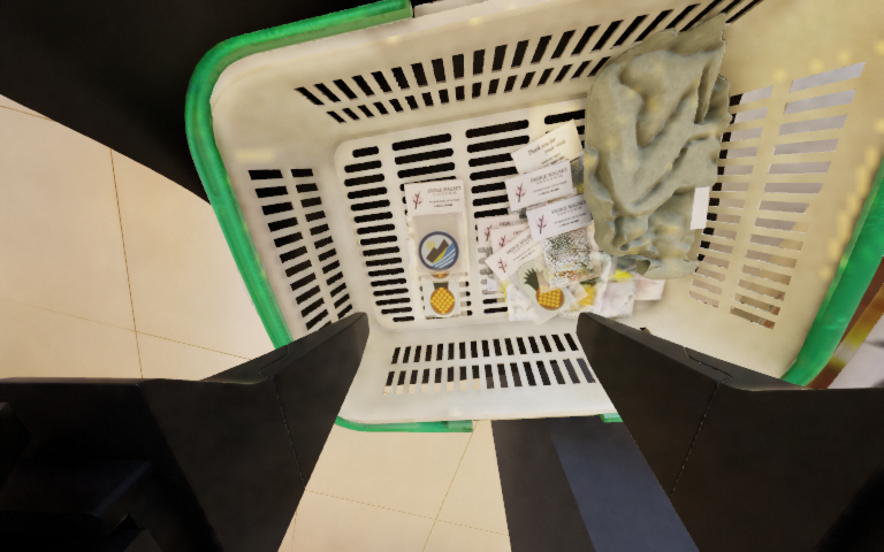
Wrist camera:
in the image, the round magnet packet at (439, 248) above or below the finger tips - Above.
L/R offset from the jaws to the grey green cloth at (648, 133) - 0.144 metres to the right.
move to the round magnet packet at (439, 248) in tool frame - 0.022 metres to the left, 0.013 metres down and 0.180 metres forward.
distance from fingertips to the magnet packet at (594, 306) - 0.246 metres.
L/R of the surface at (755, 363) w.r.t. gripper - Right.
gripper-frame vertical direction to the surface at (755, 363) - Down.
